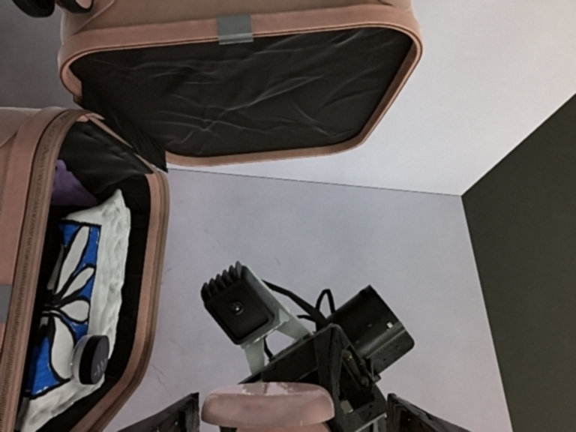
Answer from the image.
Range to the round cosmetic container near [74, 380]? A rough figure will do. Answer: 42 cm.
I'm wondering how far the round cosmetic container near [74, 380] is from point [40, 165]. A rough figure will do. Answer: 29 cm.
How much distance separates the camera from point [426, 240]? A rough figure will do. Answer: 92 cm.
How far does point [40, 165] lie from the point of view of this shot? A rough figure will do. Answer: 29 cm.
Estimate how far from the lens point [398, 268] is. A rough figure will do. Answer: 87 cm.
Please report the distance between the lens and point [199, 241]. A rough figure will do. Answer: 84 cm.
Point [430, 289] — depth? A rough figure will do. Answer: 86 cm.
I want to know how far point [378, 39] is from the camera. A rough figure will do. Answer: 37 cm.
